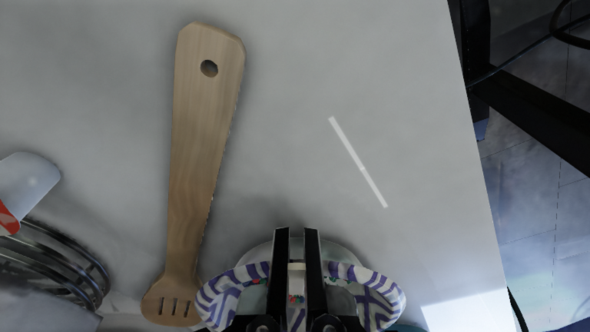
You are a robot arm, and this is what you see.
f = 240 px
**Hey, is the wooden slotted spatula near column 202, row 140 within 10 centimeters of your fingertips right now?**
Yes.

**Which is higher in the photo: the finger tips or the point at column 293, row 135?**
The point at column 293, row 135.

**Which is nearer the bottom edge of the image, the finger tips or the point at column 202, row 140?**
The finger tips.

